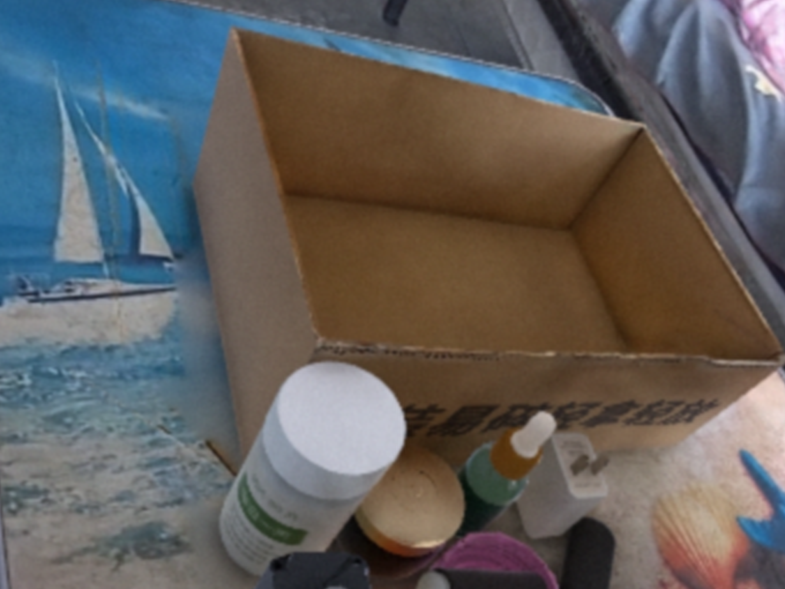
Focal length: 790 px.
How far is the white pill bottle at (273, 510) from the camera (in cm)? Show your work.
Actual size ~ 4.7 cm
Edges: (233, 486), (329, 543)
Size in the image = sqrt((329 - 233)**2 + (543 - 486)**2) = 112 px
Distance from the camera = focal length * actual size / size in the image = 790 * 4.7 / 112 = 33.2 cm
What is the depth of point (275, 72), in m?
0.430
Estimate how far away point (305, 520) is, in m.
0.312
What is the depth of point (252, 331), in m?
0.371
